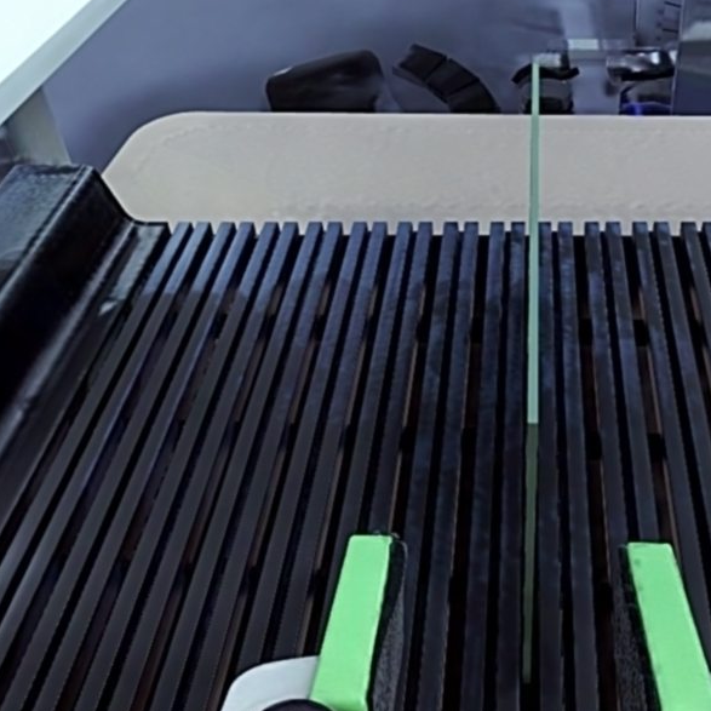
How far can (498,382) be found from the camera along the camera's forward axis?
0.833 ft

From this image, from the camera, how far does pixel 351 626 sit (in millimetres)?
133

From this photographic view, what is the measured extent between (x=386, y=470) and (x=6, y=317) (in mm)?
118

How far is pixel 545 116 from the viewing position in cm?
40.3

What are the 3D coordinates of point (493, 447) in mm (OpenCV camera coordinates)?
(35, 23, 234)

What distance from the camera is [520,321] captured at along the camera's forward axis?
0.266 m

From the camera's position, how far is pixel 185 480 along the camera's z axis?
24.2 centimetres

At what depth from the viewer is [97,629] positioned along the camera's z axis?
218 mm

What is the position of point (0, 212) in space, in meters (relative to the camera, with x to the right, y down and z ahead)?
(-0.113, -0.046, 0.296)

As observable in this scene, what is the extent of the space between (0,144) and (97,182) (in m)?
0.374

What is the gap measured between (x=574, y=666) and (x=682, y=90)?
130.3 cm

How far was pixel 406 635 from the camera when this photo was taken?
20.1 cm

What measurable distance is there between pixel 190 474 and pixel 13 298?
3.01 inches

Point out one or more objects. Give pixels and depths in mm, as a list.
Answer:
- black slotted rack [72, 418]: 266 mm
- green circuit board [533, 389]: 144 mm

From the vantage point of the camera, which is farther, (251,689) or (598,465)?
(598,465)

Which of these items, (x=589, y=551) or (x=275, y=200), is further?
(x=275, y=200)

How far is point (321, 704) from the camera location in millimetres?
117

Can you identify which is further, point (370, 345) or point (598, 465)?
point (370, 345)
